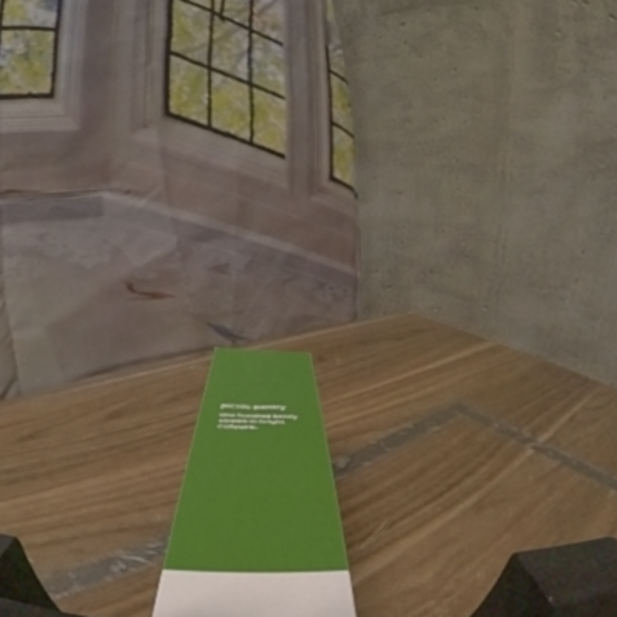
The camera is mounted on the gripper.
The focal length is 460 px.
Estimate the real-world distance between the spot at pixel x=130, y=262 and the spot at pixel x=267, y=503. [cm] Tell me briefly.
They're about 36.2 centimetres apart.
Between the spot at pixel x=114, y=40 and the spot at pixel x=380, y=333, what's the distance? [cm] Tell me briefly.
Somewhere around 48.9 centimetres.
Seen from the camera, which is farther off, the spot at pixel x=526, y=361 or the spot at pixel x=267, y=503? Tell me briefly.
The spot at pixel x=526, y=361, I'd say.
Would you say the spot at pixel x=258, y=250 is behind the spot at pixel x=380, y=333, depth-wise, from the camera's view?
nope
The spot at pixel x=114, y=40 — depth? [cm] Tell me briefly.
I'd say 37.9 centimetres.
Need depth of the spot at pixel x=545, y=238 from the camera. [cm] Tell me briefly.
About 57.3 centimetres from the camera.
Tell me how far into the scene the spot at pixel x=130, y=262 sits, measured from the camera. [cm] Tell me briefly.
I'd estimate 44.6 centimetres.
